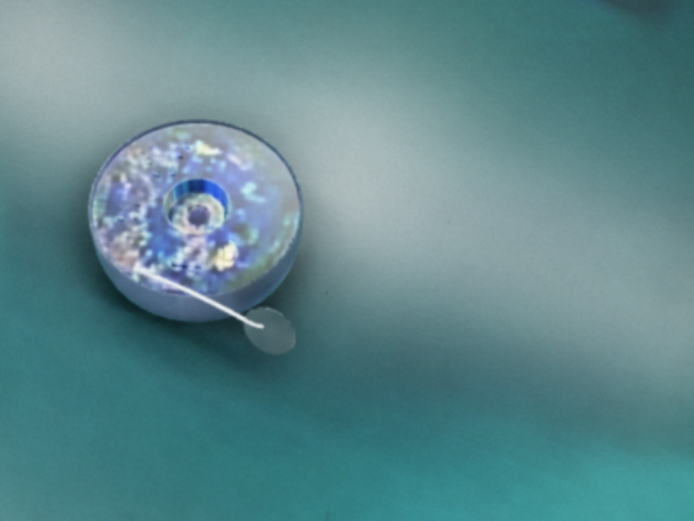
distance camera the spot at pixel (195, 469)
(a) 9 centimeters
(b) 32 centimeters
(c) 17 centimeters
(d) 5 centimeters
b
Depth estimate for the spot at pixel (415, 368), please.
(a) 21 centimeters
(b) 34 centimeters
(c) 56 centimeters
b
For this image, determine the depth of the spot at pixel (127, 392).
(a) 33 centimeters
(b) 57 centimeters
a
